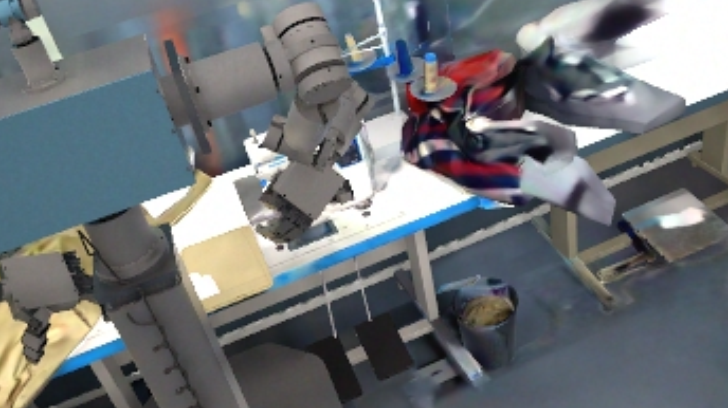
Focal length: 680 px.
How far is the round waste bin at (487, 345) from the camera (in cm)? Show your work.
True size ≈ 19.8 cm
Opposite edges: (460, 331), (518, 302)
Size in the image = √((518 − 460)² + (331 − 302)²) = 65 px
Depth = focal length × true size / size in the image = 680 × 19.8 / 65 = 207.1 cm
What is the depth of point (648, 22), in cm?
206.0
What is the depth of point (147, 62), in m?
1.029
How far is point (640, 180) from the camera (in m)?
2.752
